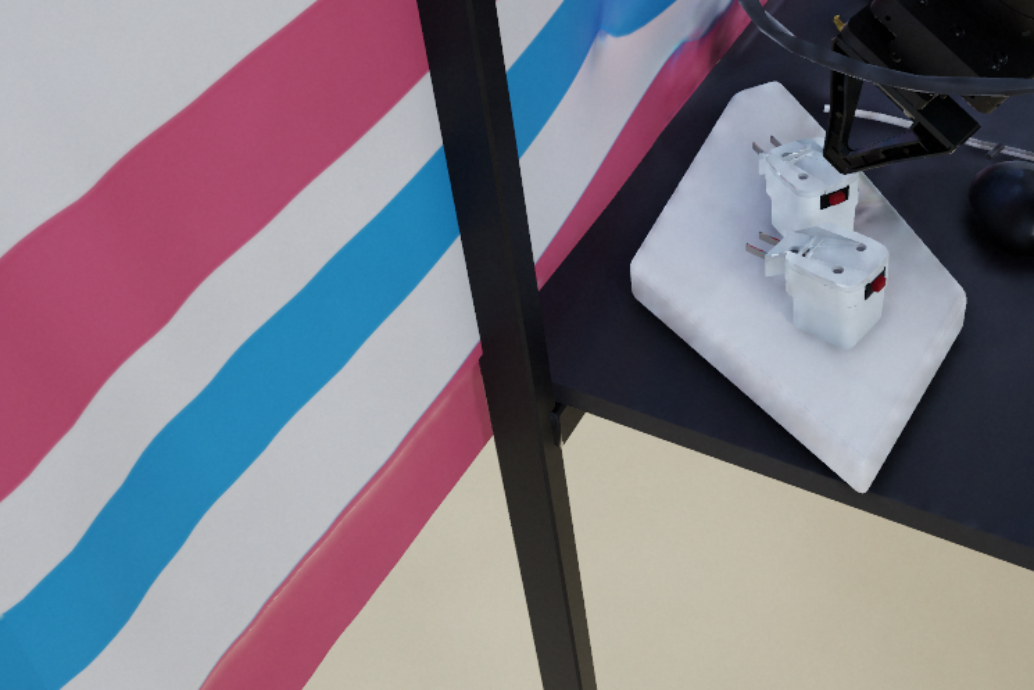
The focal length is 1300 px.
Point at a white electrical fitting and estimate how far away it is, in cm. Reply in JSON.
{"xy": [840, 290], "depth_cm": 67.8}
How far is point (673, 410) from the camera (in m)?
0.73
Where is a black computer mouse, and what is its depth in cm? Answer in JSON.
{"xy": [1015, 225], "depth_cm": 76.8}
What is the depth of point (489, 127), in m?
0.62
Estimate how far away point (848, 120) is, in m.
0.58
